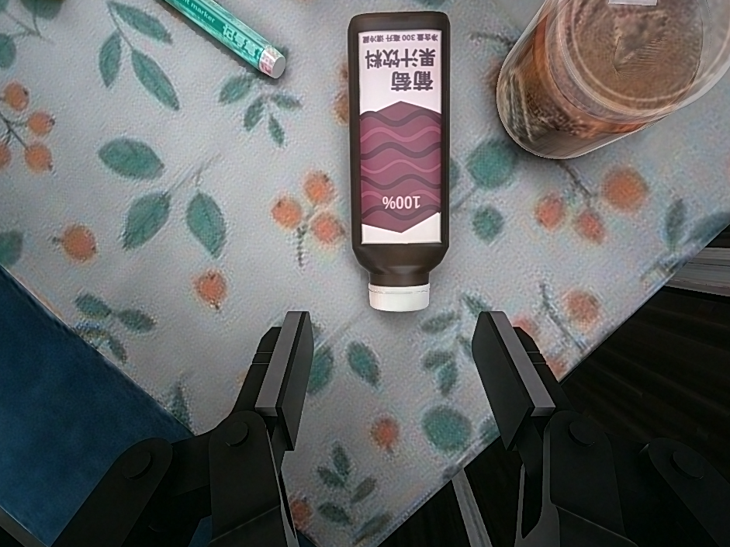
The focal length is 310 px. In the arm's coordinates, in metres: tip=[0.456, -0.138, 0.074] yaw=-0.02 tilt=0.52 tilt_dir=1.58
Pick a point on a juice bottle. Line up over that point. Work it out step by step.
Juice bottle: pixel (418, 183)
Going straight down, the gripper lands at: (387, 300)
Gap right in the picture ≈ 0.016 m
Gap up in the picture ≈ 0.064 m
Picture right, in the arm's axes = (cos(yaw), sin(yaw)) = (cos(-0.02), sin(-0.02)) = (1.000, -0.020)
Picture up, in the arm's axes = (-sin(yaw), cos(yaw)) = (0.020, 1.000)
Move = gap right × picture right + gap up × picture up = 0.016 × (1.000, -0.020) + 0.064 × (0.020, 1.000) = (0.017, 0.064) m
New position = tip + move = (0.456, -0.138) + (0.017, 0.064) = (0.473, -0.074) m
Distance to move = √(0.017² + 0.064²) = 0.066 m
Lined up already (within 0.02 m)? 0.066 ≥ 0.02, so no
